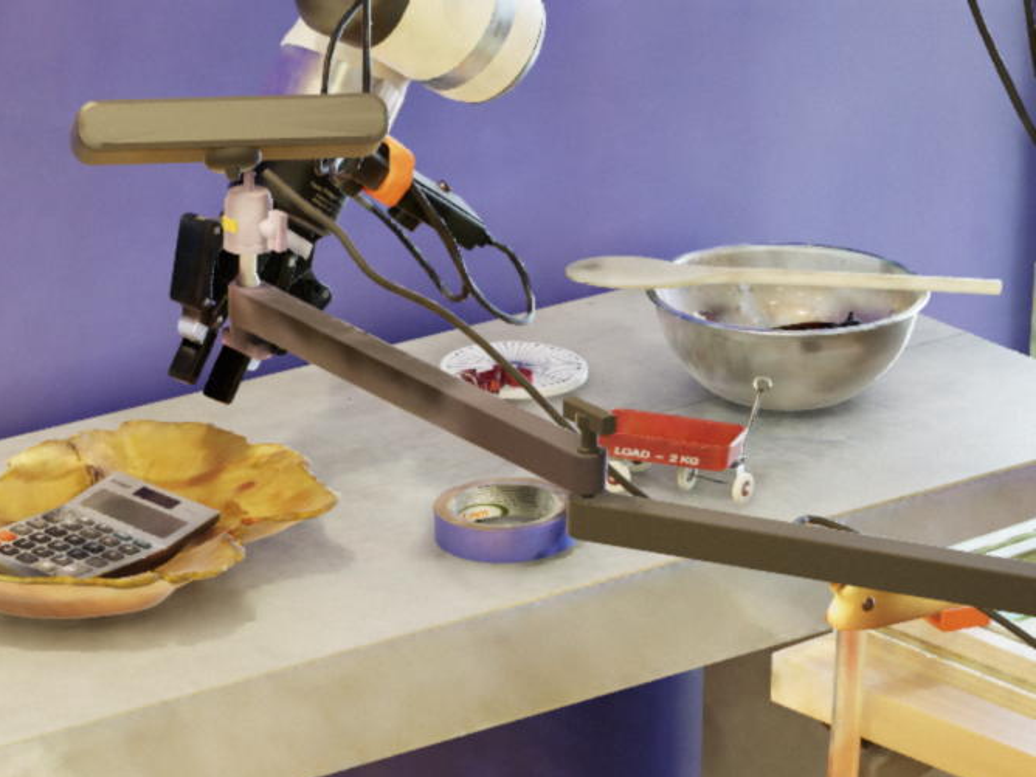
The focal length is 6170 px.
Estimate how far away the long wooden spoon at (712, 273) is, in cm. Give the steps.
True span ≈ 26.0 cm
Endpoints: (564, 271), (939, 277)
Span in the image = √((939 − 564)² + (277 − 271)²) = 375 px
Depth = focal length × true span / span in the image = 6170 × 26.0 / 375 = 427.8 cm
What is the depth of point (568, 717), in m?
4.67
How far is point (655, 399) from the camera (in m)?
4.31
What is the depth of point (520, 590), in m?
3.97
